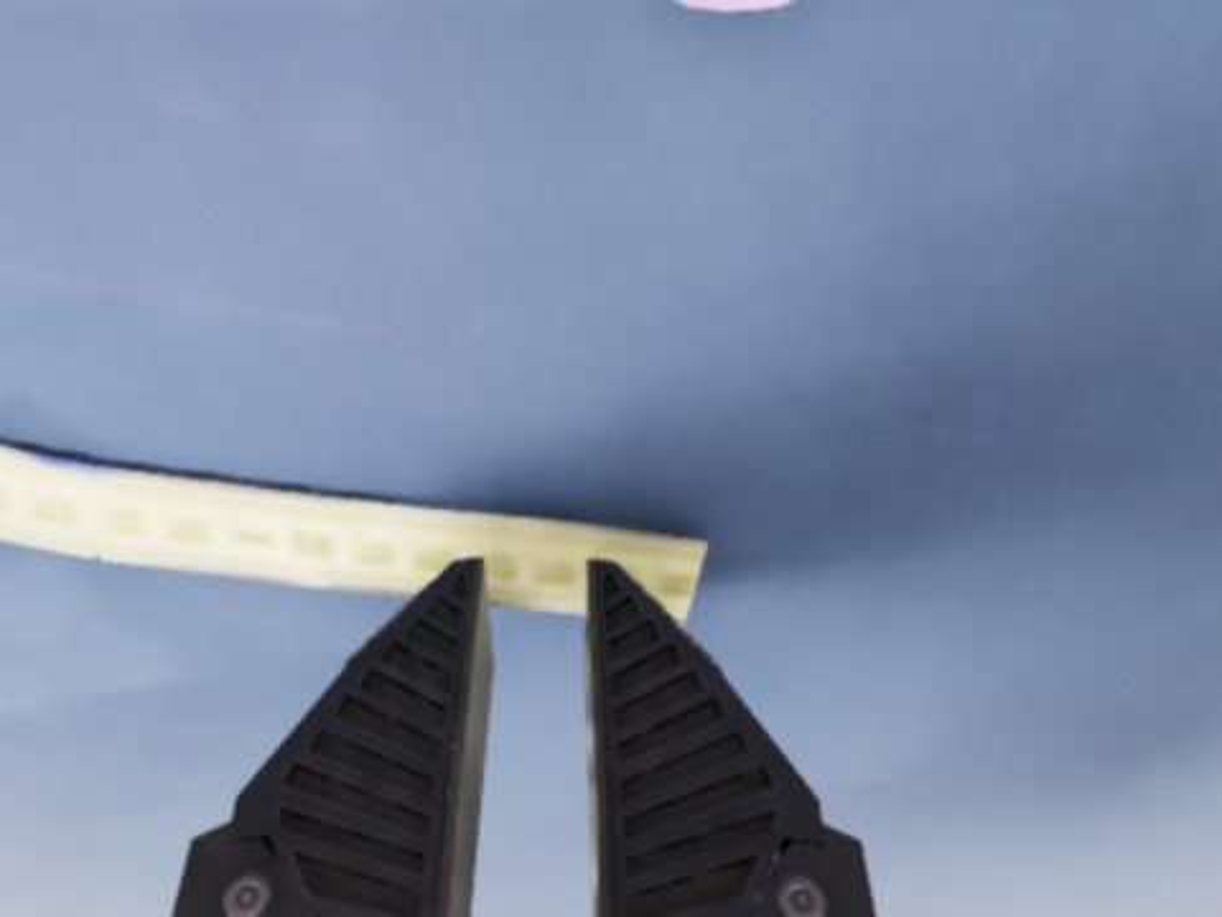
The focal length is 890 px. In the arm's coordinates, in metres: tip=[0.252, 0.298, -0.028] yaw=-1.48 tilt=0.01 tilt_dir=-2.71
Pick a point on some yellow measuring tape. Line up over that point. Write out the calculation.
Yellow measuring tape: pixel (413, 538)
Spot straight below the gripper: (538, 559)
Gap right in the image ~ -0.020 m
Gap up in the image ~ 0.005 m
Image right, in the arm's axes = (cos(yaw), sin(yaw)) = (cos(-1.48), sin(-1.48)) = (0.091, -0.996)
Image up, in the arm's axes = (-sin(yaw), cos(yaw)) = (0.996, 0.091)
Move = gap right * image right + gap up * image up = -0.020 * (0.091, -0.996) + 0.005 * (0.996, 0.091) = (0.003, 0.020) m
New position = tip + move = (0.252, 0.298) + (0.003, 0.020) = (0.255, 0.318) m
Length of the move = sqrt(0.003**2 + 0.020**2) = 0.02022 m
Already lined up (within 0.02 m)? 0.02022 >= 0.02, so no
